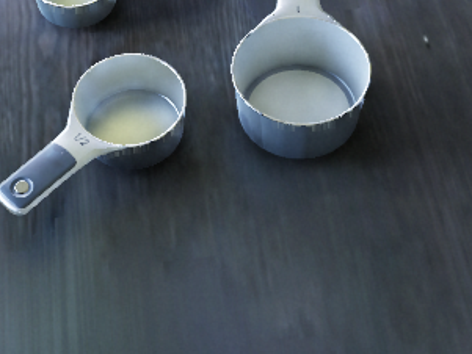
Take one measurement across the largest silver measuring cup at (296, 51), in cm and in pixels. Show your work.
True size ≈ 8.2 cm
Edge pixels: (251, 32), (369, 83)
Apparent size = √((369 − 251)² + (83 − 32)²) = 129 px
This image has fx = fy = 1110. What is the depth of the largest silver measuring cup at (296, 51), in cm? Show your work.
Depth = focal length × true size ÷ apparent size = 1110 × 8.2 ÷ 129 = 70.6 cm
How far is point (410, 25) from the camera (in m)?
0.765
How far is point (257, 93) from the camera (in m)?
0.739
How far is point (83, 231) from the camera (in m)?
0.688
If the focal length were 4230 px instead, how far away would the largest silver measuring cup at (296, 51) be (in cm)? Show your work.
Depth = focal length × true size ÷ apparent size = 4230 × 8.2 ÷ 129 = 268.9 cm
